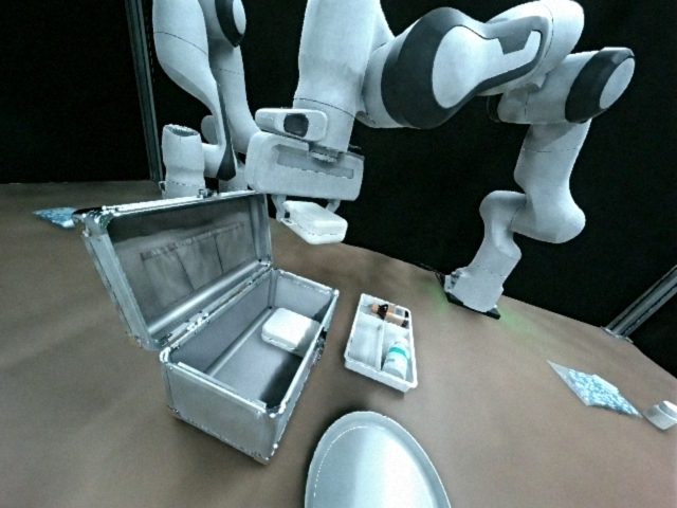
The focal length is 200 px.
closer one? the spot at (599, 346) / the white medicine bottle @ (394, 355)
Answer: the white medicine bottle @ (394, 355)
The silver case @ (208, 245) and the white medicine bottle @ (394, 355): distance? Roughly is fine.
Answer: 0.40 m
Roughly how far is the spot at (452, 286) from the white small pill box @ (316, 230) in the actual scene? Roughly is fine.
Answer: 0.72 m
whether the spot at (189, 475) is farther from the viewer than the spot at (597, 490)
Answer: no
How far back from the lens is the white small pill box @ (316, 230)? Roughly is fine.
Answer: 0.29 m
